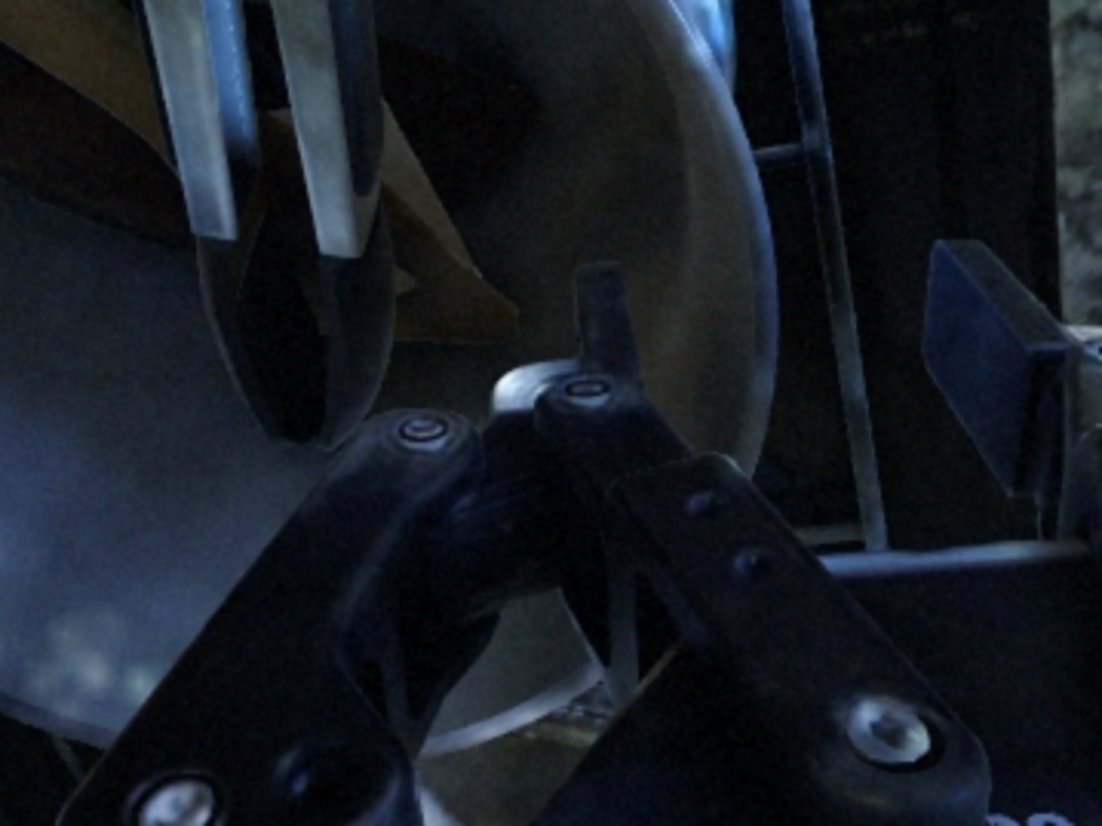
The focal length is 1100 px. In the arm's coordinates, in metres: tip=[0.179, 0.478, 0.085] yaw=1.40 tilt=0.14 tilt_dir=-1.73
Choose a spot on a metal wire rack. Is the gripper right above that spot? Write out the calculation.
Metal wire rack: at (845, 339)
Going straight down, the gripper lands at: (747, 77)
Offset right in the image ≈ 0.027 m
Offset up in the image ≈ -0.068 m
Image right, in the arm's axes = (cos(yaw), sin(yaw)) = (cos(1.40), sin(1.40)) = (0.170, 0.985)
Image up, in the arm's axes = (-sin(yaw), cos(yaw)) = (-0.985, 0.170)
Move = offset right * image right + offset up * image up = 0.027 * (0.170, 0.985) + (-0.068) * (-0.985, 0.170) = (0.072, 0.015) m
Target = tip + move = (0.179, 0.478) + (0.072, 0.015) = (0.251, 0.493) m
Length of the move = sqrt(0.072^2 + 0.015^2) = 0.074 m
Lined up (within 0.02 m)? 0.074 >= 0.02, so no
